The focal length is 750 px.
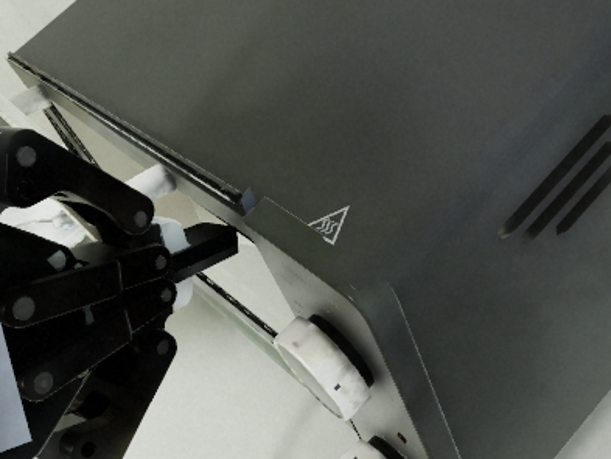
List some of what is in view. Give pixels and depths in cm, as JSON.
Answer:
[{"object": "black toaster oven", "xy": [526, 86], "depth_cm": 26.0}]

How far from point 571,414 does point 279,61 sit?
0.212 meters

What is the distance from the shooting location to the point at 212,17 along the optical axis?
39.2 cm

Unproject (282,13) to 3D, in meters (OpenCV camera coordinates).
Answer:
(-0.011, -0.102, 0.363)

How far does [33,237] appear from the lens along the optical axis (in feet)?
0.760

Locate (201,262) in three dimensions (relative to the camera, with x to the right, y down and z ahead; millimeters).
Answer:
(-40, 12, 287)

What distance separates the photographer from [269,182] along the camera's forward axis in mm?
287

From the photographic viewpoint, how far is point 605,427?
1.240 feet

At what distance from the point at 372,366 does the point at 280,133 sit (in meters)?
0.101

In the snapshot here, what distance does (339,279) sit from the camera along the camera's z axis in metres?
0.240

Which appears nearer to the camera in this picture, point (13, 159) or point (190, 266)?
point (13, 159)

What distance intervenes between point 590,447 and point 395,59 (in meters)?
0.220

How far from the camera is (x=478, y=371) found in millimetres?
287

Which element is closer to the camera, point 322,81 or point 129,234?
point 129,234

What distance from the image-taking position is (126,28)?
16.94 inches

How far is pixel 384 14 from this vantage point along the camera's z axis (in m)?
0.324

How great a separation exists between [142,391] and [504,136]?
0.153m

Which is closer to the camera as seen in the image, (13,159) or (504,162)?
(13,159)
